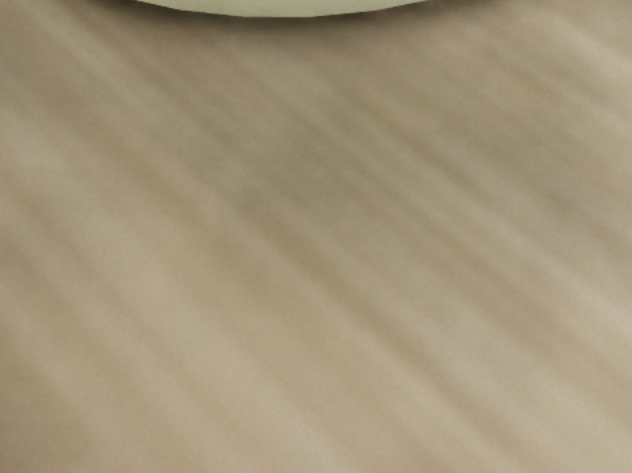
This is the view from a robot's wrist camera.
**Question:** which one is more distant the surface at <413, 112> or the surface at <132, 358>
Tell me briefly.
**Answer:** The surface at <413, 112>, I'd say.

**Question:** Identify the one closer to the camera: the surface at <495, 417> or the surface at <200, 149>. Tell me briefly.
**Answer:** Looks like the surface at <495, 417>.

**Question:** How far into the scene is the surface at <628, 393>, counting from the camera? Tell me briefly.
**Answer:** It's roughly 11 centimeters from the lens.

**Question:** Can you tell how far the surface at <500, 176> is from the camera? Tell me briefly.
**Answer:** I'd estimate 12 centimeters.

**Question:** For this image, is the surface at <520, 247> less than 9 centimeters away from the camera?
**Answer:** No

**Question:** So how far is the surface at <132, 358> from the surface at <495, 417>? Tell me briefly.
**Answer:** Looks like 4 centimeters.

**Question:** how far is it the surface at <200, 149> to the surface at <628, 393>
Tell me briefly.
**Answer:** roughly 6 centimeters

